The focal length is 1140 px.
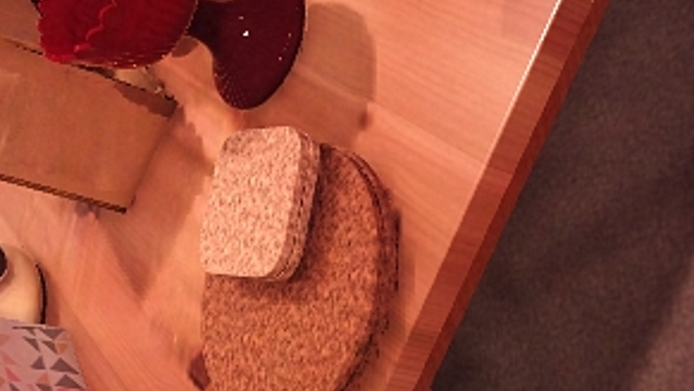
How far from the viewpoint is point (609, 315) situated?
1.489m

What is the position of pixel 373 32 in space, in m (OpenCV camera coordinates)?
(0.018, -0.110, 0.766)

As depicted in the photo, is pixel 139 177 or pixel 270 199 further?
pixel 139 177

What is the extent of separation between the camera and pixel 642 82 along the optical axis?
1.535 m

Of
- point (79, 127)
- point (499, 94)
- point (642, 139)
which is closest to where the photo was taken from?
point (499, 94)

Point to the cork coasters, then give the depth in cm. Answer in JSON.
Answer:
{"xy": [284, 168], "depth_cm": 72.8}

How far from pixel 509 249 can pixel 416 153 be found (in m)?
0.974

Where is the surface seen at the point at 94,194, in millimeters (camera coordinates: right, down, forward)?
(-213, -1, 959)

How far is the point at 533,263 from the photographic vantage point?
161.1 cm

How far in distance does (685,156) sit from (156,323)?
81.5 centimetres

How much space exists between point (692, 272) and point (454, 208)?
0.829 m

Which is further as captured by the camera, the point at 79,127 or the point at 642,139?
the point at 642,139

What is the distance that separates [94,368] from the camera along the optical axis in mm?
962

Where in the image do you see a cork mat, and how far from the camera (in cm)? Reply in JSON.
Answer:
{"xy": [292, 330], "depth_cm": 72.6}

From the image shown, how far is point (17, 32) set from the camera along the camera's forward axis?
88.2 cm

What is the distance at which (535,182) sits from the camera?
164.3cm

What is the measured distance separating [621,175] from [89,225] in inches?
30.59

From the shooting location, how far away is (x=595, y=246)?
5.029 feet

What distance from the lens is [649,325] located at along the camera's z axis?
1438mm
